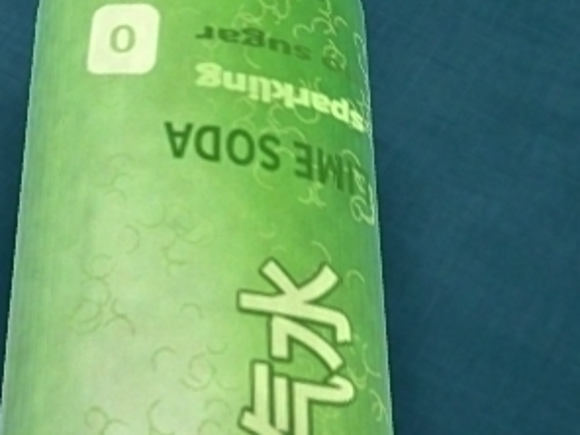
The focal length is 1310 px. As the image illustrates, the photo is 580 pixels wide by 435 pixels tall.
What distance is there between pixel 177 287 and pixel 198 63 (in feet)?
0.118

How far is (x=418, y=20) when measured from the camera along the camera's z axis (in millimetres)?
266

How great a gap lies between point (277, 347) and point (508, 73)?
111 millimetres

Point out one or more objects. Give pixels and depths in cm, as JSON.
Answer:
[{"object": "green drink can", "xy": [138, 347], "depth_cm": 16.7}]

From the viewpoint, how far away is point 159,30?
192 millimetres

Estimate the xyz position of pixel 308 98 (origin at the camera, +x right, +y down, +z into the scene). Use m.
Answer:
(0.003, -0.017, 0.192)

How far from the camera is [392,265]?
238mm

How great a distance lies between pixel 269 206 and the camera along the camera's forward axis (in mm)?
179

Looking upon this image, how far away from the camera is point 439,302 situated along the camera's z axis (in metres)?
0.235

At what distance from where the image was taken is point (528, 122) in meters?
0.255

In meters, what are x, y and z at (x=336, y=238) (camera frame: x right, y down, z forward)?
(0.006, 0.003, 0.184)

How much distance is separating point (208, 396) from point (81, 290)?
0.024 meters

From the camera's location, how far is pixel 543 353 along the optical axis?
0.231 meters

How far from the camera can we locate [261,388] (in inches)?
6.52

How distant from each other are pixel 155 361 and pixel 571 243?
103 mm
